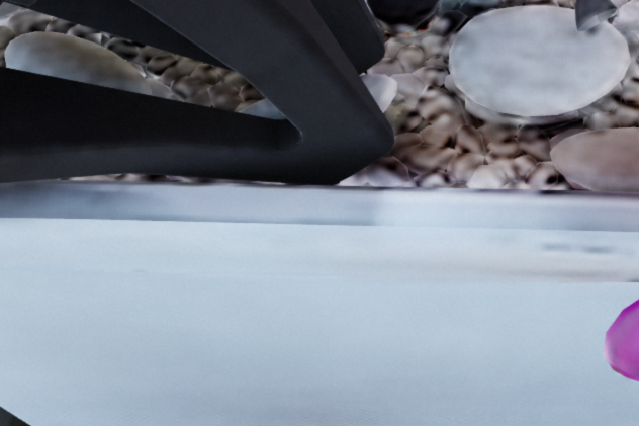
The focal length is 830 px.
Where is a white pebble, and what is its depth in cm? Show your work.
Pixel: (547, 45)
Edges: (449, 60), (630, 60)
Apparent size = 630 - 449 = 181 px
Real size: about 3.1 cm
Distance = focal length * real size / apparent size = 830 * 3.1 / 181 = 14.2 cm
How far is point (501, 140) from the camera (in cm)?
14.0
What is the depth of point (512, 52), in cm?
14.1
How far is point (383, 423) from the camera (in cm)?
20.3
